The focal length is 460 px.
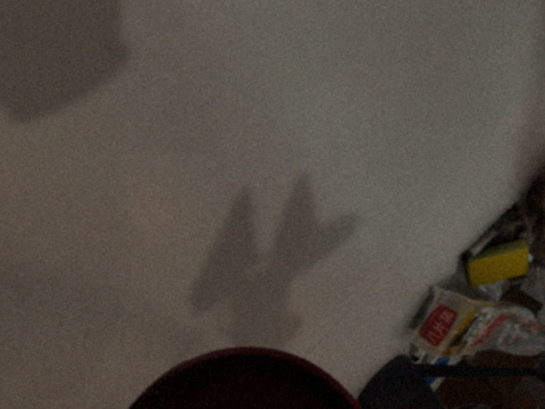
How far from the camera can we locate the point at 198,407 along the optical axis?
0.272 ft

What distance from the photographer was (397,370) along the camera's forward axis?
848 mm

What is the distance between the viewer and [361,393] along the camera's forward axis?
0.854 metres

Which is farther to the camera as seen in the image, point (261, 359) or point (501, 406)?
point (501, 406)

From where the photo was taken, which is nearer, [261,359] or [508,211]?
[261,359]

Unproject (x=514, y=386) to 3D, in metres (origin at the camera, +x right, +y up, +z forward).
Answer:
(0.726, -0.545, 1.326)

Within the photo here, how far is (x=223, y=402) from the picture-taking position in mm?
83

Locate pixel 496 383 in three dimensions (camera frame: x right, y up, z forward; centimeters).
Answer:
(70.1, -55.9, 138.8)

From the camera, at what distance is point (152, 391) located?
3.28 inches

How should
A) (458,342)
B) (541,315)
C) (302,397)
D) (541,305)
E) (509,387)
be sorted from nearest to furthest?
1. (302,397)
2. (458,342)
3. (541,315)
4. (541,305)
5. (509,387)

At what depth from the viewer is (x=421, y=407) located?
812 mm

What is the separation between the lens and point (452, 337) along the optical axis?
0.742 m

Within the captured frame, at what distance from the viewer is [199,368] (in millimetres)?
85

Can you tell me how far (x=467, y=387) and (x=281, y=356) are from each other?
5.219 feet

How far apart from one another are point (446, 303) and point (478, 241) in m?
0.122

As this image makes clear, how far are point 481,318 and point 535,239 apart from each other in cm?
18.9

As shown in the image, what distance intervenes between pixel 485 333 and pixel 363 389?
0.804 feet

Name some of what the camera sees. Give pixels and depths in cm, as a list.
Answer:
- watering can [396, 393]: 82.5 cm
- brown bag [529, 223]: 78.3 cm
- yellow sponge [495, 258]: 76.5 cm
